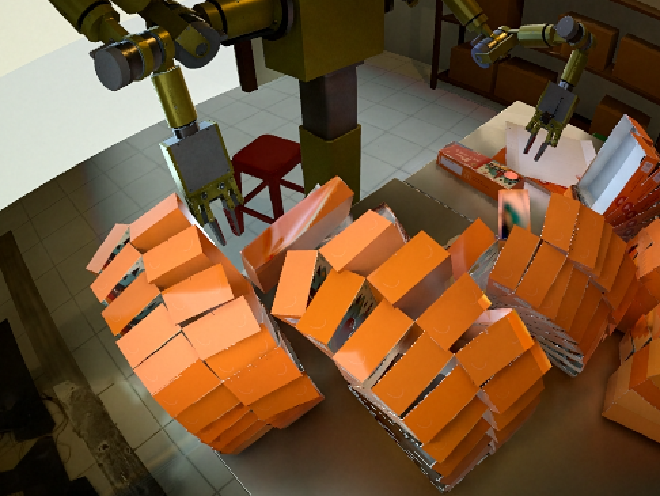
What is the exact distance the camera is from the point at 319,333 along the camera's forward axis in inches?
18.38

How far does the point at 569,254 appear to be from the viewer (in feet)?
1.824

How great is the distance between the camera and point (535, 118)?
100.1 centimetres

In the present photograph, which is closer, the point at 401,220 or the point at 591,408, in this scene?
the point at 591,408

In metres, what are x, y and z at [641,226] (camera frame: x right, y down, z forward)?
(0.794, -0.052, 0.854)

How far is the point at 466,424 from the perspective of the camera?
0.461 m

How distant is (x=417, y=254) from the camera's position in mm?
483

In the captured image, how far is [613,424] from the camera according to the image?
0.634 meters

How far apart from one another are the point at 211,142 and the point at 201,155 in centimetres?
2.6

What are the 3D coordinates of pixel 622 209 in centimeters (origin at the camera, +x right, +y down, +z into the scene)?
(69.5, -8.7, 81.7)

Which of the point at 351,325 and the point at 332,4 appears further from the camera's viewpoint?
the point at 332,4

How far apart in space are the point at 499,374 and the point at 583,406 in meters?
0.395

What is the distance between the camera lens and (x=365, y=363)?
1.470 ft

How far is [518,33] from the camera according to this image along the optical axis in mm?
1016

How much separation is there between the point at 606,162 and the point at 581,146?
1.228 ft

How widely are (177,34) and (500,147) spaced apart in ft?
3.430

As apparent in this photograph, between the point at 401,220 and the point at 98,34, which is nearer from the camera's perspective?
the point at 98,34

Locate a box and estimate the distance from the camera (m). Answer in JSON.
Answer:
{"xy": [260, 260], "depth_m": 0.728}
